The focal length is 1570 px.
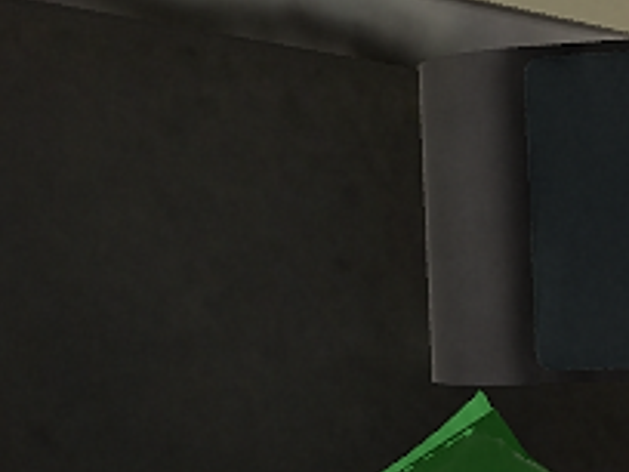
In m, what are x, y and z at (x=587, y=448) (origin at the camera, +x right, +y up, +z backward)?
(0.032, -0.025, -0.187)

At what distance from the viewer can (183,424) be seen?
16.6cm

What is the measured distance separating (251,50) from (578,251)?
85mm

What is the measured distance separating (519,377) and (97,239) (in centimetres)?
6.9

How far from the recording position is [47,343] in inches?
6.41

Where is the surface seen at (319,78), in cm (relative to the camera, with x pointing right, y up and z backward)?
(0.1, 1.9, -19.2)

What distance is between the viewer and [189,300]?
0.172m

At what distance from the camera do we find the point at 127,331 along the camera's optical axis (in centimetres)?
16.7

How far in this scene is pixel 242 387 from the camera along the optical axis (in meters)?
0.171

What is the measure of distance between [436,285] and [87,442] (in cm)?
5.5

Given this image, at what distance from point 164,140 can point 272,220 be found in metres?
0.015

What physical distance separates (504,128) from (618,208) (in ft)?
0.033

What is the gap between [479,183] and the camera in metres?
0.115

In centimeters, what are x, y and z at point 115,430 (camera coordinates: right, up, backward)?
(-2.1, -2.0, -16.2)

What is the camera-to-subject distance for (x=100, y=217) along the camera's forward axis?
0.562ft

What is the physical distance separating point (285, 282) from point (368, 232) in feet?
0.044

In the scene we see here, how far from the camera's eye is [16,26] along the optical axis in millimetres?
176

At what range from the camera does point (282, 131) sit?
187mm
